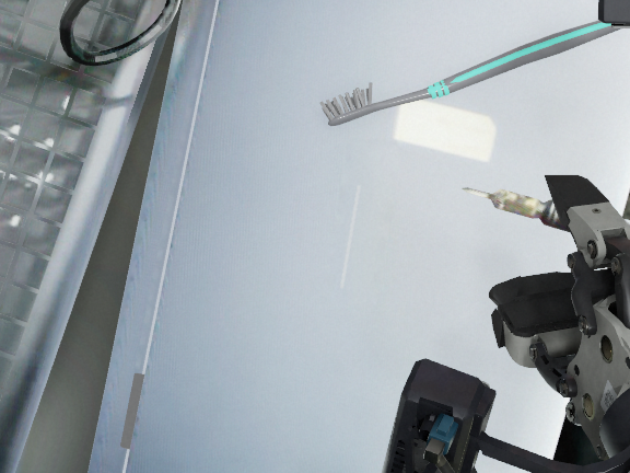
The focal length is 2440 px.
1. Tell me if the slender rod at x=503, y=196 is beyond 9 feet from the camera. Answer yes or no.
no
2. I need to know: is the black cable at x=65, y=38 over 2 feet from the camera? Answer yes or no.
yes
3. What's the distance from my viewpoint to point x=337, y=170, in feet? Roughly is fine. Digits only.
4
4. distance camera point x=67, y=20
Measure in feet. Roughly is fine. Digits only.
4
